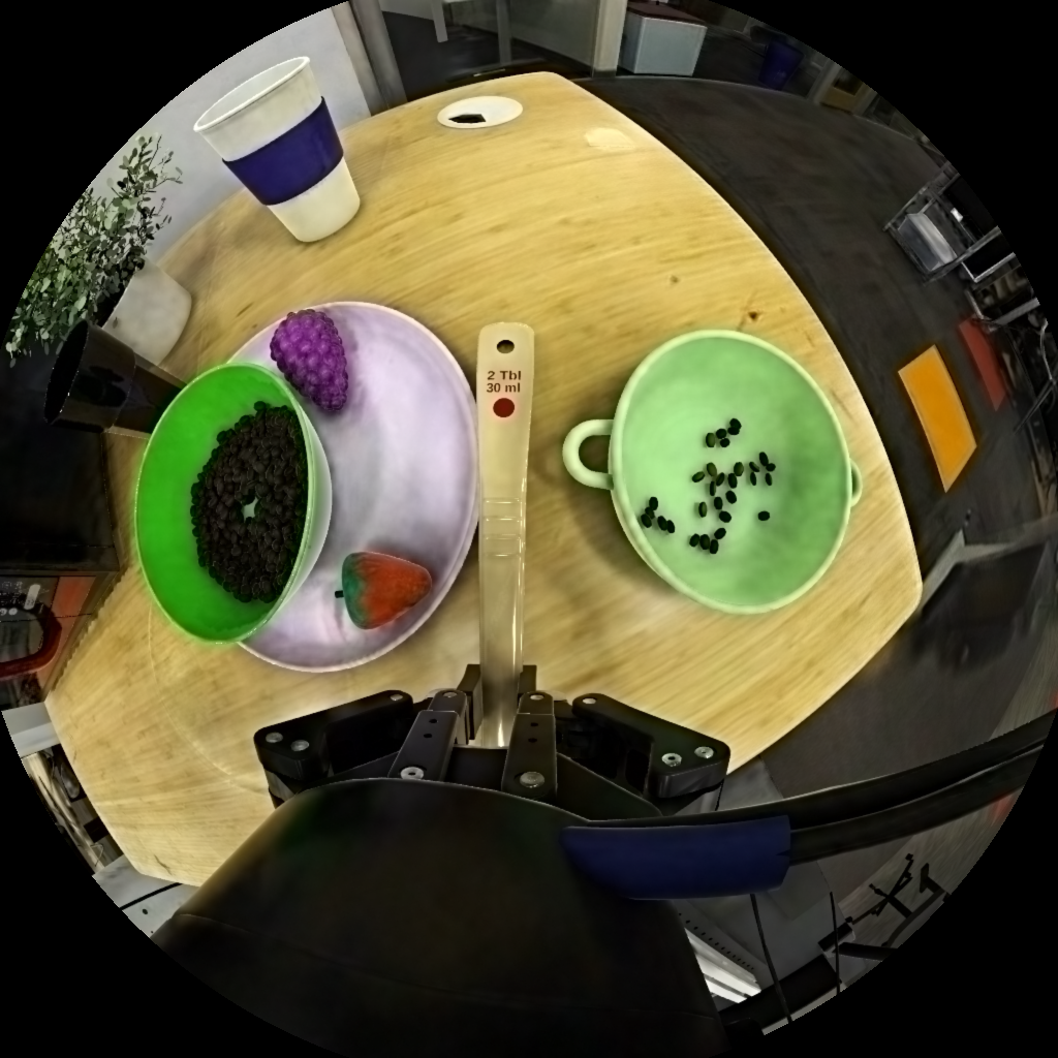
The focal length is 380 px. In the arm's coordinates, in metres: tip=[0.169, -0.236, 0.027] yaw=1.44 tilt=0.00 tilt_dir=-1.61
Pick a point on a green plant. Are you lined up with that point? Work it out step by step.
Green plant: at (157, 315)
Spot straight below the gripper: (508, 653)
Error right in the picture ≈ -0.324 m
Error up in the picture ≈ 0.267 m
Picture right, in the arm's axes = (cos(yaw), sin(yaw)) = (cos(1.44), sin(1.44)) = (0.130, 0.991)
Picture up, in the arm's axes = (-sin(yaw), cos(yaw)) = (-0.991, 0.130)
Move = error right · picture right + error up · picture up = -0.324 · (0.130, 0.991) + 0.267 · (-0.991, 0.130) = (-0.307, -0.286) m
New position = tip + move = (0.169, -0.236) + (-0.307, -0.286) = (-0.138, -0.522) m
Length of the move = √((-0.307)² + (-0.286)²) = 0.420 m
Lined up (within 0.02 m)? 0.420 ≥ 0.02, so no
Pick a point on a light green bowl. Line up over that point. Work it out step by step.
Light green bowl: at (752, 392)
Spot straight below the gripper: (508, 653)
Error right in the picture ≈ 0.159 m
Error up in the picture ≈ 0.165 m
Picture right, in the arm's axes = (cos(yaw), sin(yaw)) = (cos(1.44), sin(1.44)) = (0.130, 0.991)
Picture up, in the arm's axes = (-sin(yaw), cos(yaw)) = (-0.991, 0.130)
Move = error right · picture right + error up · picture up = 0.159 · (0.130, 0.991) + 0.165 · (-0.991, 0.130) = (-0.143, 0.179) m
New position = tip + move = (0.169, -0.236) + (-0.143, 0.179) = (0.026, -0.057) m
Length of the move = √((-0.143)² + 0.179²) = 0.229 m
Lined up already (within 0.02 m)? 0.229 ≥ 0.02, so no
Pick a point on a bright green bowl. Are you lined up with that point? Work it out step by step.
Bright green bowl: at (201, 532)
Spot straight below the gripper: (508, 653)
Error right in the picture ≈ -0.214 m
Error up in the picture ≈ 0.072 m
Picture right, in the arm's axes = (cos(yaw), sin(yaw)) = (cos(1.44), sin(1.44)) = (0.130, 0.991)
Picture up, in the arm's axes = (-sin(yaw), cos(yaw)) = (-0.991, 0.130)
Move = error right · picture right + error up · picture up = -0.214 · (0.130, 0.991) + 0.072 · (-0.991, 0.130) = (-0.099, -0.203) m
New position = tip + move = (0.169, -0.236) + (-0.099, -0.203) = (0.070, -0.439) m
Length of the move = √((-0.099)² + (-0.203)²) = 0.226 m
Lined up (within 0.02 m)? 0.226 ≥ 0.02, so no
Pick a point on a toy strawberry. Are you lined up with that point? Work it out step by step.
Toy strawberry: at (373, 574)
Spot straight below the gripper: (508, 653)
Error right in the picture ≈ -0.067 m
Error up in the picture ≈ 0.051 m
Picture right, in the arm's axes = (cos(yaw), sin(yaw)) = (cos(1.44), sin(1.44)) = (0.130, 0.991)
Picture up, in the arm's axes = (-sin(yaw), cos(yaw)) = (-0.991, 0.130)
Move = error right · picture right + error up · picture up = -0.067 · (0.130, 0.991) + 0.051 · (-0.991, 0.130) = (-0.059, -0.060) m
New position = tip + move = (0.169, -0.236) + (-0.059, -0.060) = (0.110, -0.296) m
Length of the move = √((-0.059)² + (-0.060)²) = 0.084 m
Lined up (within 0.02 m)? 0.084 ≥ 0.02, so no
